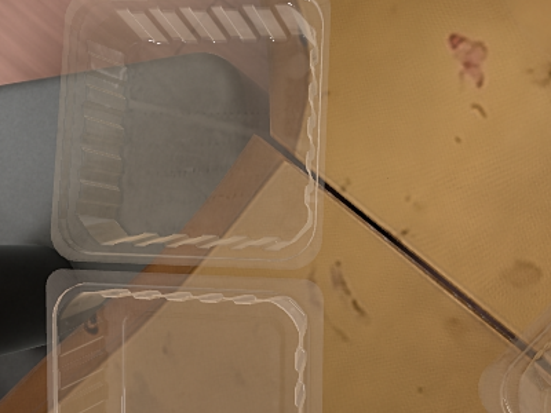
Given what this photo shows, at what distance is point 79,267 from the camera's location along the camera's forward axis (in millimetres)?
829

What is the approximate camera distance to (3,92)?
87.5 cm

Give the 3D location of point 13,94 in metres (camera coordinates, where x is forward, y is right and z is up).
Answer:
(0.870, -0.339, 0.147)

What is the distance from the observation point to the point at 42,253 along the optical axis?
80.2 cm

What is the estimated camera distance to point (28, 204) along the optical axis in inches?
33.64

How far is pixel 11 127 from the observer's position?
868mm

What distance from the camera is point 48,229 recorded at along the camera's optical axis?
844mm

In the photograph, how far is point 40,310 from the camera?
0.755 m

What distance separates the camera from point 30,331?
75.2 cm

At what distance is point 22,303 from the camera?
28.53 inches

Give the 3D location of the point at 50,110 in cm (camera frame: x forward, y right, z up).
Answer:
(85.3, -28.7, 12.4)

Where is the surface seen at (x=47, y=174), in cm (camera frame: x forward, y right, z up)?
(84.9, -28.9, 4.2)
